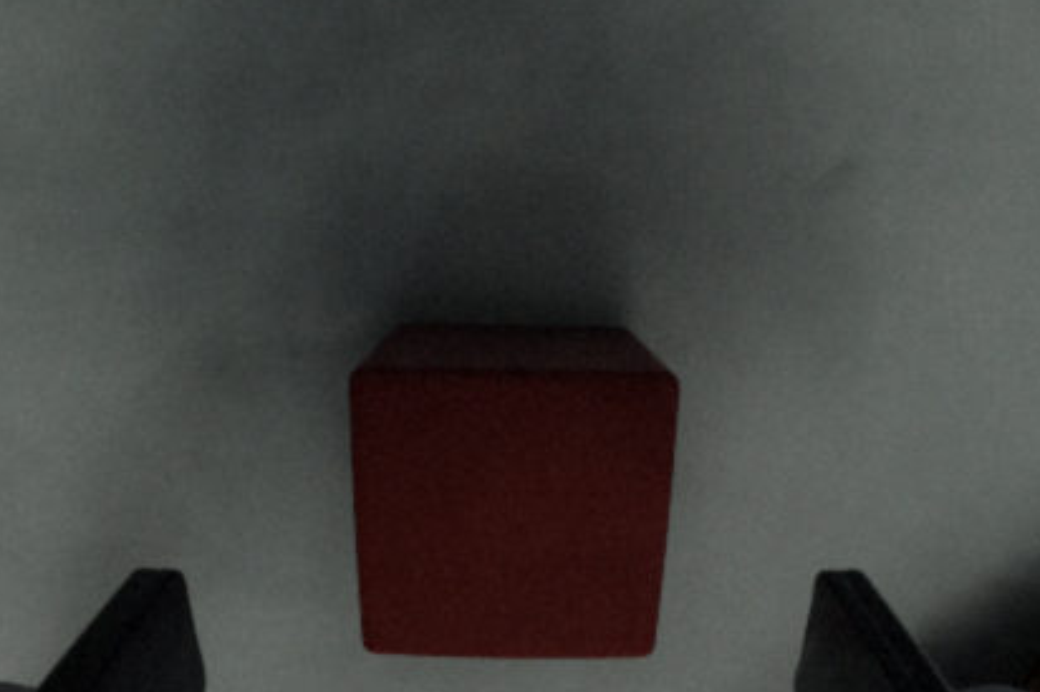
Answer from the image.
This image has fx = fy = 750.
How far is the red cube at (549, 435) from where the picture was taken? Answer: About 0.111 meters.
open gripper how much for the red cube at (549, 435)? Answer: It measures about 0.049 meters.
